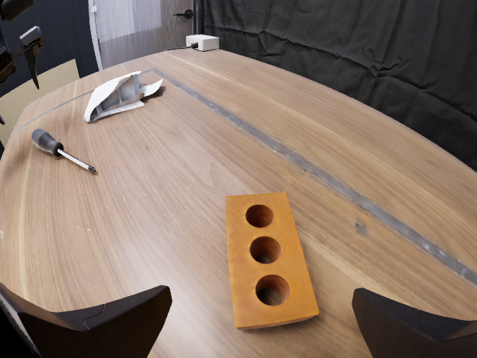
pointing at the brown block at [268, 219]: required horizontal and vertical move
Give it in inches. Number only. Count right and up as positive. (0.1, 0.7)
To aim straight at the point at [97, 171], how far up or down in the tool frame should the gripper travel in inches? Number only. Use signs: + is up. 2.0
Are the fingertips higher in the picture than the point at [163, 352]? yes
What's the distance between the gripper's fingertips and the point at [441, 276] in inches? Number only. 7.8
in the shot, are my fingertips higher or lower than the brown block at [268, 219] lower
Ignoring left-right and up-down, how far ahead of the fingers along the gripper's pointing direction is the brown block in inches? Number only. 3.4
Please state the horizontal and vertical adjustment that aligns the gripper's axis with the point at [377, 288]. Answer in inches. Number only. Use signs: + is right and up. (3.8, -1.8)
